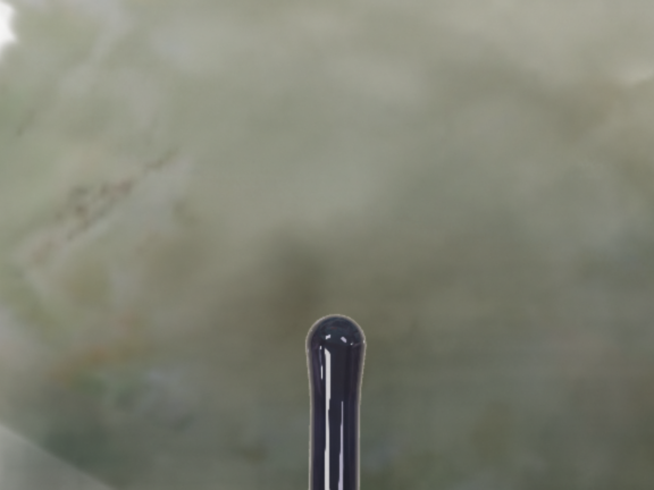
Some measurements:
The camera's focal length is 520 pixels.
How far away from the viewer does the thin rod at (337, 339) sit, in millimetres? 69
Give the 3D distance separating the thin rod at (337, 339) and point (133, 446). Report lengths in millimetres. 41
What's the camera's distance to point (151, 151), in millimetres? 90
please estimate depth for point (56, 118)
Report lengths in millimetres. 91
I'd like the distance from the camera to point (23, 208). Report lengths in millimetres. 89
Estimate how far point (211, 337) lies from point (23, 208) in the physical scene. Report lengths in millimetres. 39
